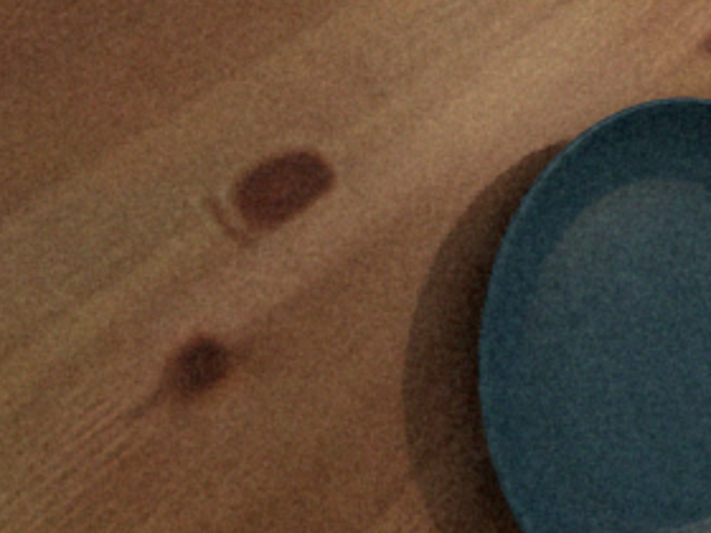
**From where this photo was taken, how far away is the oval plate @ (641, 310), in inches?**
I'd say 9.6 inches.

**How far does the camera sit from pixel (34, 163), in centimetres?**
Approximately 21.1 centimetres.

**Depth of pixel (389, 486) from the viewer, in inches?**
I'd say 9.0 inches.

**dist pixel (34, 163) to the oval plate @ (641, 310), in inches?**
8.2 inches

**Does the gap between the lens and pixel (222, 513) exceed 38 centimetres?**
no

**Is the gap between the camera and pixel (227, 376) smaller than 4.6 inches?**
no

